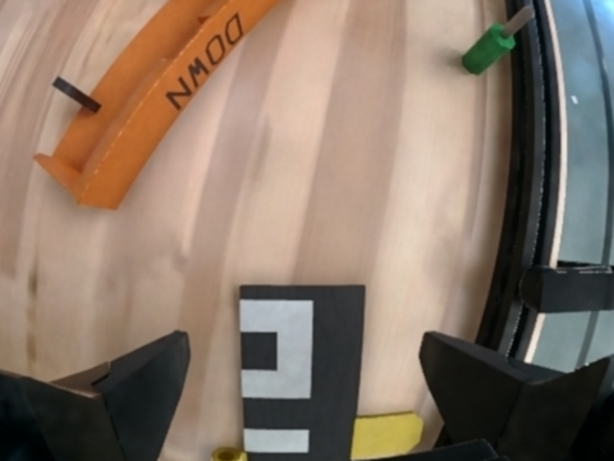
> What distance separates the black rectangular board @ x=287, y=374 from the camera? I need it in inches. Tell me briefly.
It's 5.0 inches away.
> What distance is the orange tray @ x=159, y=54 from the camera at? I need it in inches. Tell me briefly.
5.0 inches or so.
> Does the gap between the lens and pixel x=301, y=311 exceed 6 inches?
No.
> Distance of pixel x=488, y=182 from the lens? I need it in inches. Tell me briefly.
Maybe 5.4 inches.
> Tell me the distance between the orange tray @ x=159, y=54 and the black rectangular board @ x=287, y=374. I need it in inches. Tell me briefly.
It comes to 6.2 inches.
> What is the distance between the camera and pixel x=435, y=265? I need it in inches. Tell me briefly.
5.3 inches.
